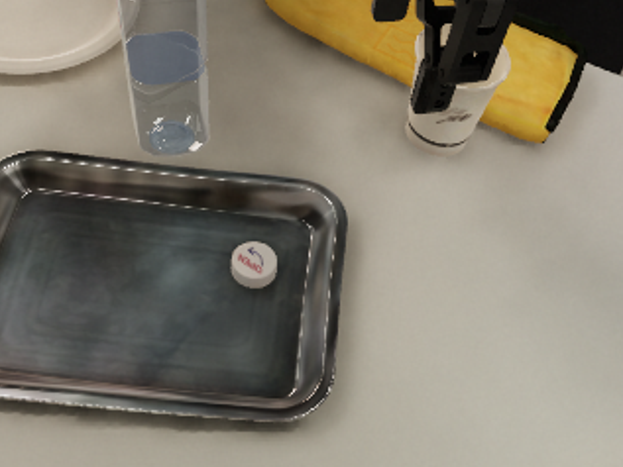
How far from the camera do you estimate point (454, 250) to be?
0.59m

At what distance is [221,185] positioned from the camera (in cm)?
58.2

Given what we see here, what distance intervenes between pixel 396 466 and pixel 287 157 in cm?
26.0

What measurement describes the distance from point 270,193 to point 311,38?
195 mm

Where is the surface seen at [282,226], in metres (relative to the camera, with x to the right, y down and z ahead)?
(-0.021, -0.005, 0.586)

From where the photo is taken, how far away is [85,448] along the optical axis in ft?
1.57

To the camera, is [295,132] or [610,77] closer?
[295,132]

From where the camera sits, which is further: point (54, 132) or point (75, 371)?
point (54, 132)

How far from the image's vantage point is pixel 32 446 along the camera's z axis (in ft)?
1.57

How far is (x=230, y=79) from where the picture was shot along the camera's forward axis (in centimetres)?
67.0

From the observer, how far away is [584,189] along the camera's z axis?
640 mm

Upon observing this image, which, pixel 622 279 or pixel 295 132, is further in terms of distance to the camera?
pixel 295 132

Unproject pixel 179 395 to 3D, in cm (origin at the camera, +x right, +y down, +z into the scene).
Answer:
(-8.2, 10.2, 49.3)

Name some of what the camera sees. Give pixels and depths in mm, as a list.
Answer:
- white bottle cap (252, 267): 548 mm
- steel tray (114, 332): 525 mm
- white plate (50, 6): 694 mm

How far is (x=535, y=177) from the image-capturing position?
2.106 feet

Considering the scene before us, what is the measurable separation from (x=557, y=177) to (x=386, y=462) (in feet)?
0.97

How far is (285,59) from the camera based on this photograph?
69.0 cm

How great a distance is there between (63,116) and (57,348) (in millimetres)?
201
